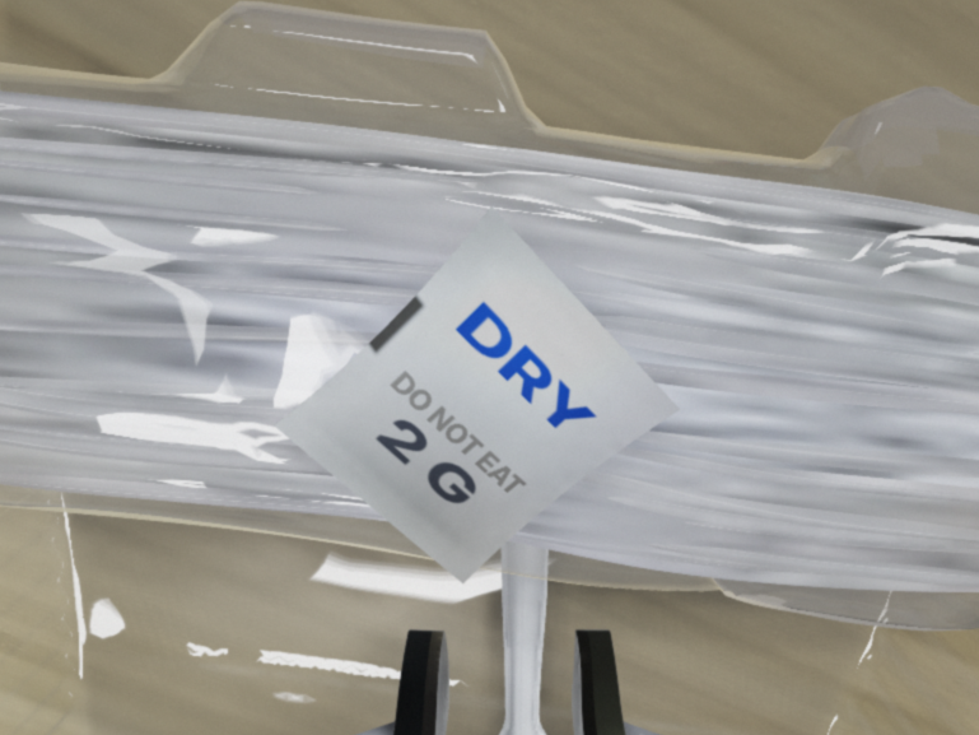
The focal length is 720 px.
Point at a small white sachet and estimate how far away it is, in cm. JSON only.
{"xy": [506, 405], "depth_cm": 10.2}
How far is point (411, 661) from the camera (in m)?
0.14
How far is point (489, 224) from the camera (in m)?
0.09
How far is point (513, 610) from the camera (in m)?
0.16
